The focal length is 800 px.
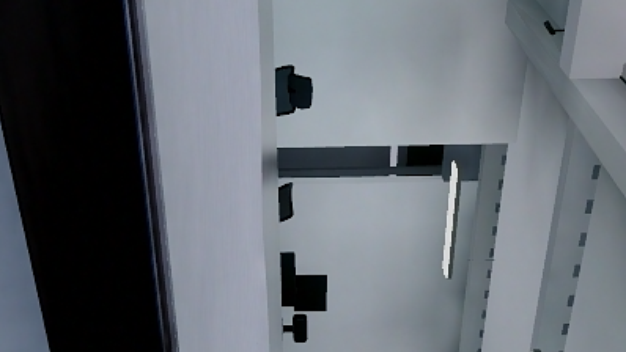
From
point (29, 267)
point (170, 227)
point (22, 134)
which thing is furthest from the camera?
point (29, 267)

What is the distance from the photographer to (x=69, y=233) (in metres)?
0.107

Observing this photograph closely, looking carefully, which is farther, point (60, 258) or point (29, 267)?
point (29, 267)

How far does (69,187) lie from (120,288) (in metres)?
0.017

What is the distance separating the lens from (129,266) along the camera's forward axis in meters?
0.110

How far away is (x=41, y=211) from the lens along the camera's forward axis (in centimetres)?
10.5

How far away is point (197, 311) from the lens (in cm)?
9.2

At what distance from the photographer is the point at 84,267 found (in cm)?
11.0

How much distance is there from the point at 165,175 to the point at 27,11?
0.111 feet

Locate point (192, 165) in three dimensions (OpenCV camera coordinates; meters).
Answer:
(-0.014, -0.001, 0.091)

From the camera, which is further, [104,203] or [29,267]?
[29,267]

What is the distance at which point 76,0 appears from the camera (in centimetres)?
9.1

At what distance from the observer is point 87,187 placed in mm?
103

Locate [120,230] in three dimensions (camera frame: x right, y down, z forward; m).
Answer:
(-0.026, 0.007, 0.107)

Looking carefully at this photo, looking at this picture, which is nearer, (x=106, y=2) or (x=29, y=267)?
(x=106, y=2)

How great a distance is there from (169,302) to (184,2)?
0.109ft

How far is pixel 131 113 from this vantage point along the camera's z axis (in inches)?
3.87

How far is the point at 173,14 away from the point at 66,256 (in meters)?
0.045

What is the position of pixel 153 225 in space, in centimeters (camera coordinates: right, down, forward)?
(-1.5, 0.5, 7.2)

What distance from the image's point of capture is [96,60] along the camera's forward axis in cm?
9.5

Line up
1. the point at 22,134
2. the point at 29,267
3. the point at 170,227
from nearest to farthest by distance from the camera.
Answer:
the point at 170,227 → the point at 22,134 → the point at 29,267

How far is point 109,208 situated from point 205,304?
0.061ft
